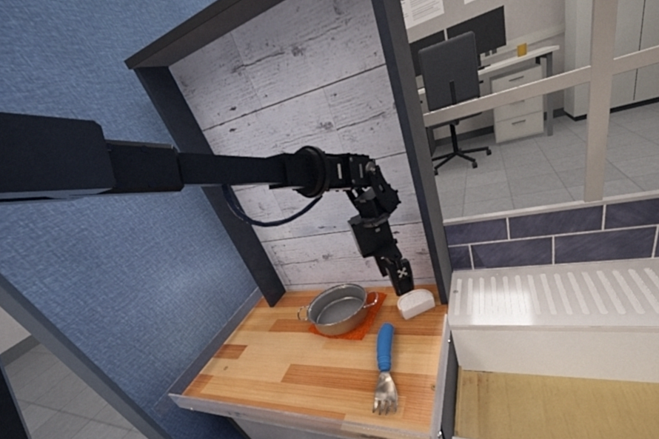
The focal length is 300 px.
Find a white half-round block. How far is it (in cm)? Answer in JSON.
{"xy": [420, 298], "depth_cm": 46.2}
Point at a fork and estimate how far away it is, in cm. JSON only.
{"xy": [388, 393], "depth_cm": 35.5}
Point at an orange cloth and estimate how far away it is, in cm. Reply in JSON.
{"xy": [372, 311], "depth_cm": 49.3}
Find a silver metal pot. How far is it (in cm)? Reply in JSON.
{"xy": [338, 312], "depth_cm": 51.3}
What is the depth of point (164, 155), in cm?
17.8
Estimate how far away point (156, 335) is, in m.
0.45
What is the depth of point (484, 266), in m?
0.50
